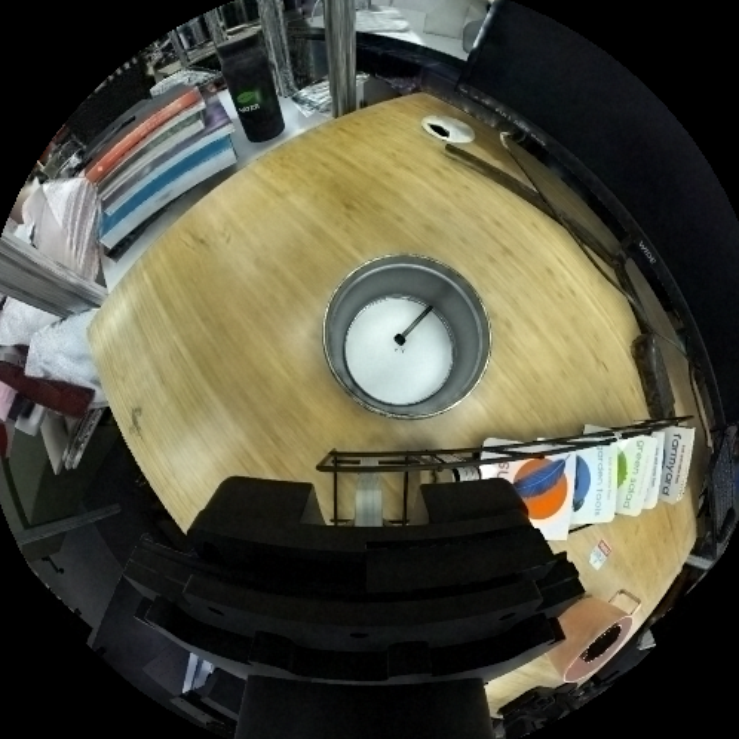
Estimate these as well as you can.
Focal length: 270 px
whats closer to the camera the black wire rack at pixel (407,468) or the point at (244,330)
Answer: the black wire rack at pixel (407,468)
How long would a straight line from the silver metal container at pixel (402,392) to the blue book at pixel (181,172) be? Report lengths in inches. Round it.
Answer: 18 inches
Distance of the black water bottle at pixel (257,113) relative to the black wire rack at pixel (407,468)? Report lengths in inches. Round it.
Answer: 22 inches
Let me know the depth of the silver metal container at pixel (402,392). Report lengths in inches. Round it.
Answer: 9 inches
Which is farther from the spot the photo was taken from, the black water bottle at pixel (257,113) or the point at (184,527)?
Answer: the black water bottle at pixel (257,113)
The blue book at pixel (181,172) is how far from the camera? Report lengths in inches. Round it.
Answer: 11 inches
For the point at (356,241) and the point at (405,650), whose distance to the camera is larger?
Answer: the point at (356,241)
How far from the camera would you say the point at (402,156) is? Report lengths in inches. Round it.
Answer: 12 inches
